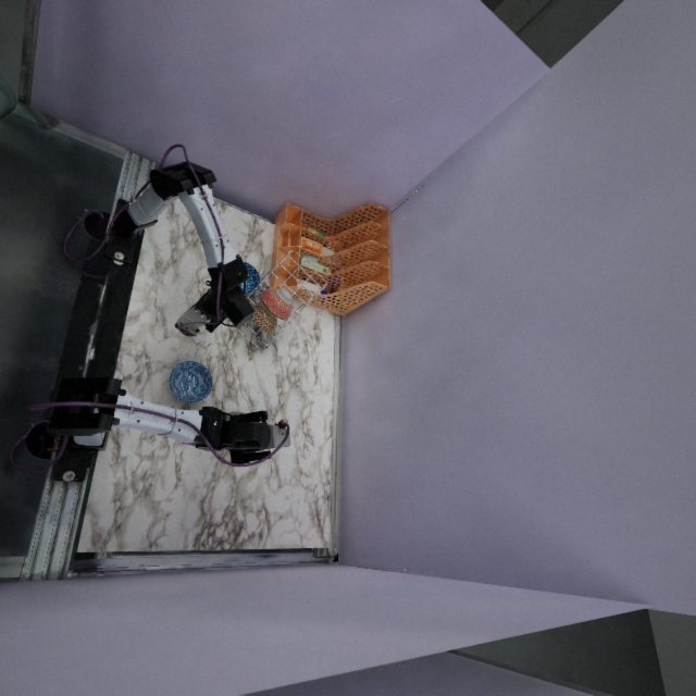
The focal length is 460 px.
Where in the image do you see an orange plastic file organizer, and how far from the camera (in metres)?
(374, 280), 1.639 metres

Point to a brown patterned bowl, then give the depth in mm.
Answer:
(270, 320), 1402 mm

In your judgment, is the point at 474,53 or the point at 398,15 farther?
the point at 474,53

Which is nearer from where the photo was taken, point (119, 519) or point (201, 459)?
point (119, 519)

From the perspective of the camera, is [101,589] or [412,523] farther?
[412,523]

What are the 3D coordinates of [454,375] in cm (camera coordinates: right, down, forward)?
(28.6, 7.5, 122.9)

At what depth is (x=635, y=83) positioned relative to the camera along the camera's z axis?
0.962 m

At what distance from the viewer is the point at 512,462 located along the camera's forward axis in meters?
1.026

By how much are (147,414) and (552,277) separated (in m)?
0.905

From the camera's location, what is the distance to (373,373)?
5.025 feet

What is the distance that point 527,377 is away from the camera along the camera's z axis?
1040 millimetres

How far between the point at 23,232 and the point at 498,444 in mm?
1318

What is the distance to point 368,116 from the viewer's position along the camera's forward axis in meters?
1.315

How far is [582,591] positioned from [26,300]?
1.406 meters

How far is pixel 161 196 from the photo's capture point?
3.462ft

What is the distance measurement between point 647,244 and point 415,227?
753 mm

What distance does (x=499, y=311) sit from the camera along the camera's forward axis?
1147 mm

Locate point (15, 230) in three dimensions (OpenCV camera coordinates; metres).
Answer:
(-0.862, -0.306, 1.184)

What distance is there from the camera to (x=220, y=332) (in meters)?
1.441
